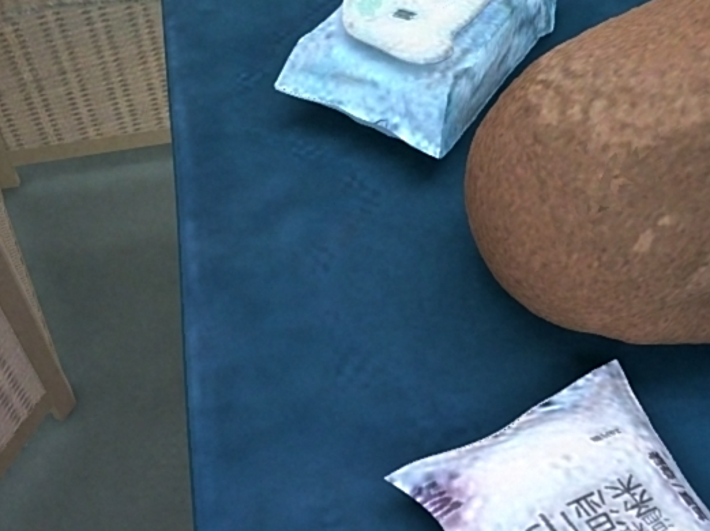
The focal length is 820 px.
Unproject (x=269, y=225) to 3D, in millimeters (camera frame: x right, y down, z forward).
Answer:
(-44, -21, 422)

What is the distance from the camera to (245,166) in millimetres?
449

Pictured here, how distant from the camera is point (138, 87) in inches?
54.73

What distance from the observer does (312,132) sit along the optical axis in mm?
466

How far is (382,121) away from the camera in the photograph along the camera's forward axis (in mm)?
436

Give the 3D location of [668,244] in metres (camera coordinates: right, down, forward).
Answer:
(0.112, -0.008, 0.291)

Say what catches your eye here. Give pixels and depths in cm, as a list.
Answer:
- brown plush toy (683,180): 27.8 cm
- light blue wet wipes pack (414,10): 45.0 cm

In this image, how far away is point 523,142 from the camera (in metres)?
0.310

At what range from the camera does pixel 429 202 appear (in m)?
0.431

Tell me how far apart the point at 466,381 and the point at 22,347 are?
0.837 metres

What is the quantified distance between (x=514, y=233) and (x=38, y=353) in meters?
0.909

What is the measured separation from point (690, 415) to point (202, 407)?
8.22 inches

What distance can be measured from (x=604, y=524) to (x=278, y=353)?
6.17 inches

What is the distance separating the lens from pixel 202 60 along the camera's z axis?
1.673 ft

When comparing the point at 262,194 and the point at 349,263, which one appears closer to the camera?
the point at 349,263

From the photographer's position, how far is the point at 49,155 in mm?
1459

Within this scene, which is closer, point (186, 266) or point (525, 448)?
point (525, 448)

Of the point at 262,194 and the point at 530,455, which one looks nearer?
the point at 530,455
